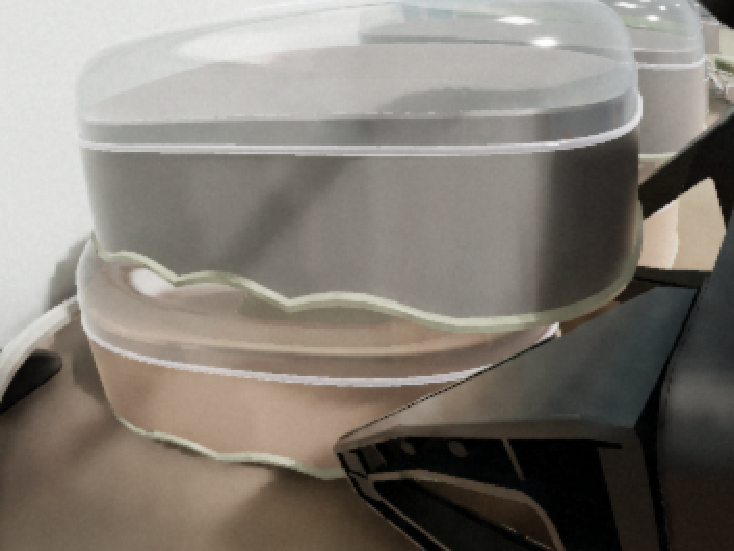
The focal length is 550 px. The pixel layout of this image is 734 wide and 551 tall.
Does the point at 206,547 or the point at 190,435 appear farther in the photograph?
the point at 190,435

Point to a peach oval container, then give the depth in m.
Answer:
(204,421), 0.126 m

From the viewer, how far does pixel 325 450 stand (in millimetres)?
121

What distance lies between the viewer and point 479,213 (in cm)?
7.9

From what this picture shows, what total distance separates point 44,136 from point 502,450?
0.204 m

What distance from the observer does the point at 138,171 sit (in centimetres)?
10.1

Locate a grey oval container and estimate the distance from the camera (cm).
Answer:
[572,240], 8.2 cm

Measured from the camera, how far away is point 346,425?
4.57 inches

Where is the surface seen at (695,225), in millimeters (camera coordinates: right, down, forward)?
(151, -24, 221)

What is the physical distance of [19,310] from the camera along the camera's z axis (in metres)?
0.182

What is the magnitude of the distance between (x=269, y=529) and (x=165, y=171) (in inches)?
3.14

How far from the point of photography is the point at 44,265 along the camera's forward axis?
191mm

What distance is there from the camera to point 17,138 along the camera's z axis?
17.6cm

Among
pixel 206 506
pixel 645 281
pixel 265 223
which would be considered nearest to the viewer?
pixel 265 223

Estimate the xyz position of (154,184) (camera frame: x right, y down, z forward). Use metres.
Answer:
(-0.041, -0.018, 0.100)

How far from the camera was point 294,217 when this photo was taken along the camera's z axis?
8.8cm
